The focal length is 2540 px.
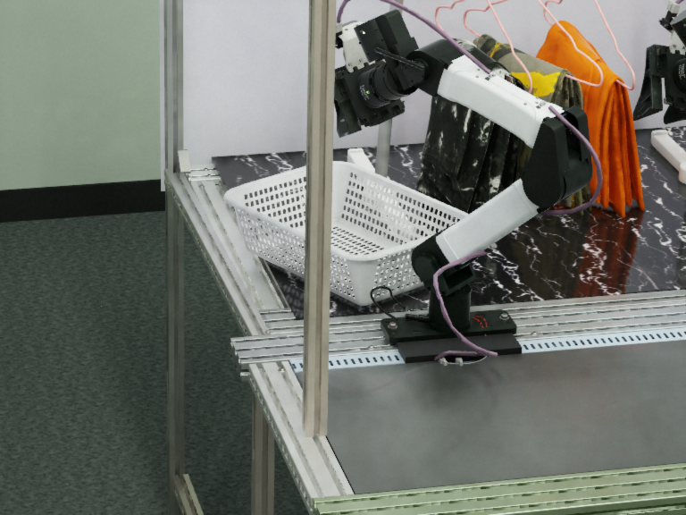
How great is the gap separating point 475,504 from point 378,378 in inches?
15.46

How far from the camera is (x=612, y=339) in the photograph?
12.645 ft

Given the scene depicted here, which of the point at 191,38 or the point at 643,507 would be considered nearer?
the point at 643,507

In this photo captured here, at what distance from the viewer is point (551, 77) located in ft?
13.744

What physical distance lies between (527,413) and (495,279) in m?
0.466

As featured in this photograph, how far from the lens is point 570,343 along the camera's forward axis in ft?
12.586

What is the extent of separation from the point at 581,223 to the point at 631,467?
0.860m

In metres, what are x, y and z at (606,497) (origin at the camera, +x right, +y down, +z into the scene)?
(0.353, 0.321, 3.400)

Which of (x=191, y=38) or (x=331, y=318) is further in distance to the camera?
(x=191, y=38)

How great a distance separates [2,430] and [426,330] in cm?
159.8

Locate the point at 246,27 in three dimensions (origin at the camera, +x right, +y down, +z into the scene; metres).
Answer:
(-0.169, -0.401, 4.431)

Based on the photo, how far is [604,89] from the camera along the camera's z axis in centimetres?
419.5

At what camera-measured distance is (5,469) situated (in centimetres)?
502.2

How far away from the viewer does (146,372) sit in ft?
17.840

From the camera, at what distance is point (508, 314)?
12.751ft

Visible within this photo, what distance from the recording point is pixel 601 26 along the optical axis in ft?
15.058

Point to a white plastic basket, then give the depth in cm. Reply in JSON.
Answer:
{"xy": [364, 283], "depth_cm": 389.4}

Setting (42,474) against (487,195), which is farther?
(42,474)
